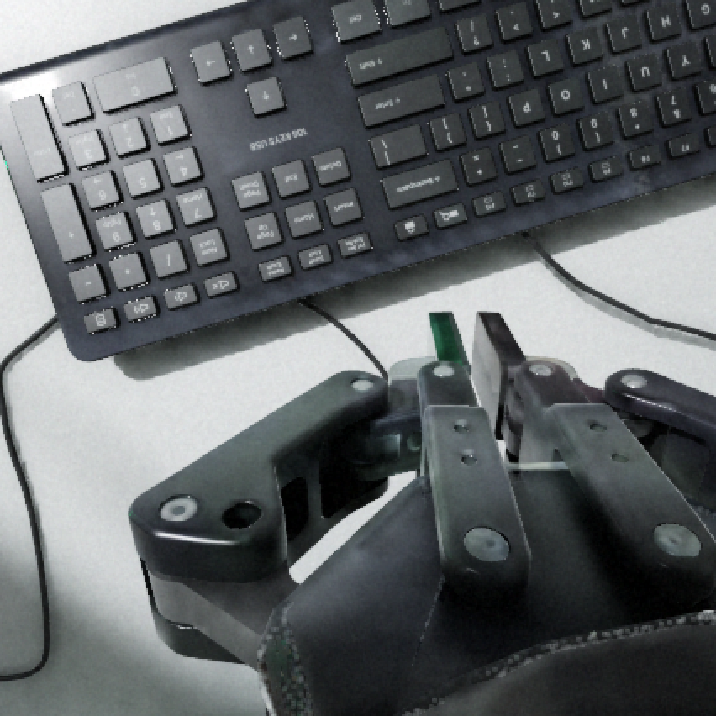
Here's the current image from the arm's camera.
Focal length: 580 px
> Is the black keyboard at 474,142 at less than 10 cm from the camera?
no
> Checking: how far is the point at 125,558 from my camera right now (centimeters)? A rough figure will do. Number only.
32
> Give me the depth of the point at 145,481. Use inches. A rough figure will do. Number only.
12
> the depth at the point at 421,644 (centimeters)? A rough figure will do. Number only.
7
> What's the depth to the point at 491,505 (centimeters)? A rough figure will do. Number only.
8
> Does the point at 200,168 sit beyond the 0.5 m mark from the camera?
no
